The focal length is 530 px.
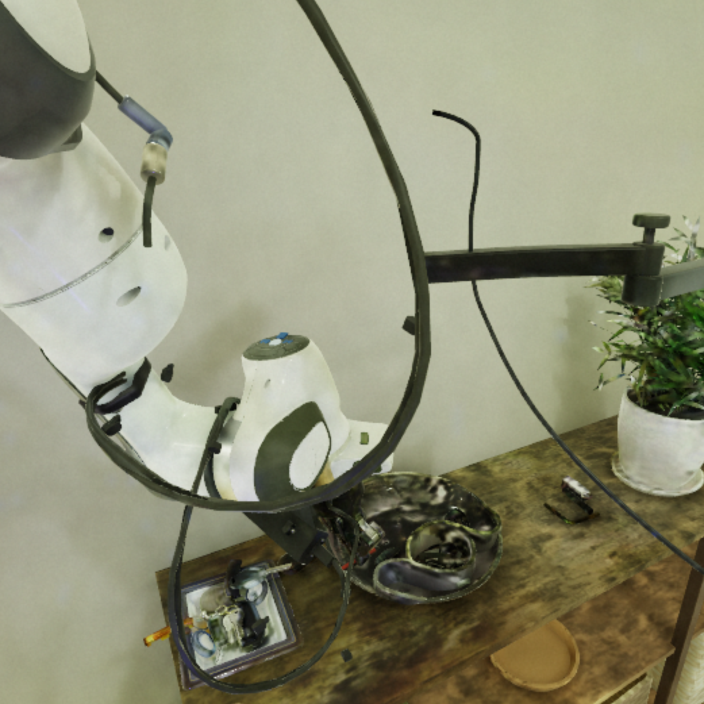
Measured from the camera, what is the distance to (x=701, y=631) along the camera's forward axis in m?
1.051

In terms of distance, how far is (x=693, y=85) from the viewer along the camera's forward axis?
99.9cm

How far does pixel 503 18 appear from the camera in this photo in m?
0.778

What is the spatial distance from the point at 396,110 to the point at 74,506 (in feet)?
2.316

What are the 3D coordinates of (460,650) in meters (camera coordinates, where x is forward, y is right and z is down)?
(0.662, 0.139, 0.382)

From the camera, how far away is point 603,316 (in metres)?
1.097

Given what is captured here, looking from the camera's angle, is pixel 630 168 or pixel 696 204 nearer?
pixel 630 168

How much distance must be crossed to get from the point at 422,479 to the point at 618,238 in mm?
628

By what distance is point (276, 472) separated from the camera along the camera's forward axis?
468 mm

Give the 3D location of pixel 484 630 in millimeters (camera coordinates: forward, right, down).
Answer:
(688, 177, 371)

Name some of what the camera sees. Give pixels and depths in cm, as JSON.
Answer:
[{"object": "potted plant", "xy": [658, 461], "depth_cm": 91.0}]

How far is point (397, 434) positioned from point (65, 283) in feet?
0.684

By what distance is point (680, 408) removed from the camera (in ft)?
3.011

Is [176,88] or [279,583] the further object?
[279,583]

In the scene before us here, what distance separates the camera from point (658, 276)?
39.1cm

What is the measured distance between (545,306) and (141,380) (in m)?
0.788

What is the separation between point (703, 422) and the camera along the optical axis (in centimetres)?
86.3
